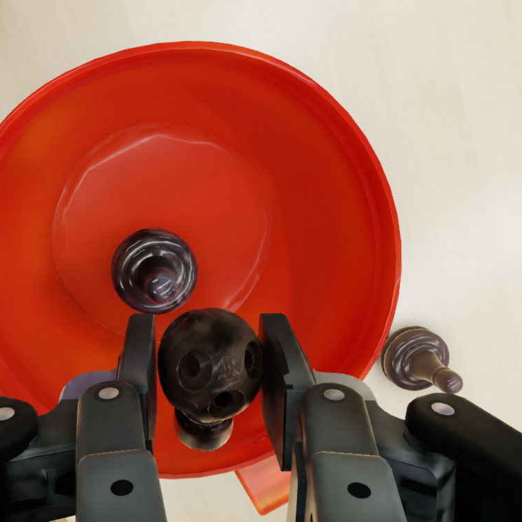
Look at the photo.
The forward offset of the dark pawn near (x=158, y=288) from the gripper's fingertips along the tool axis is 2 inches.
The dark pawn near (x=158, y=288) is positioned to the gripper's left.
